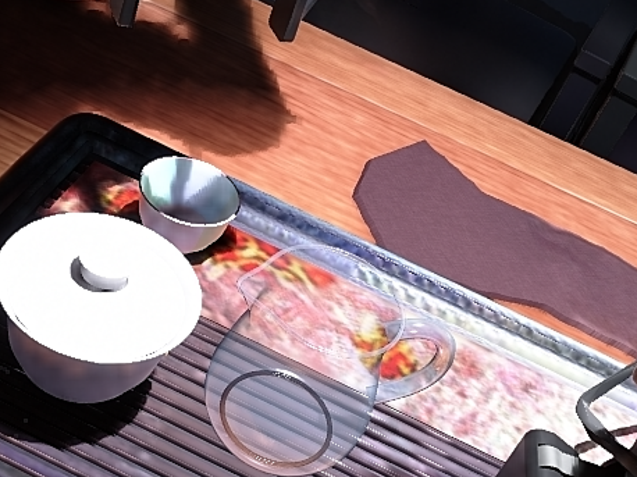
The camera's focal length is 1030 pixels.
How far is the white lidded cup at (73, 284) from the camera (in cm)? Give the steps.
Actual span: about 8.5 cm
Endpoints: (19, 230), (155, 367)
Span in the image = sqrt((155 - 19)^2 + (367 - 230)^2) = 193 px
Distance = focal length * actual span / span in the image = 1030 * 8.5 / 193 = 45.4 cm
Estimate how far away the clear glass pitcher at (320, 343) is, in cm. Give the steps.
Actual span: about 10.3 cm
Endpoints: (214, 431), (392, 285)
Span in the image = sqrt((392 - 214)^2 + (431 - 285)^2) = 230 px
Distance = focal length * actual span / span in the image = 1030 * 10.3 / 230 = 46.1 cm
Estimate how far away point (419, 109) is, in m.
0.857
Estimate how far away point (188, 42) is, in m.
0.820
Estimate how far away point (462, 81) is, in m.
1.375
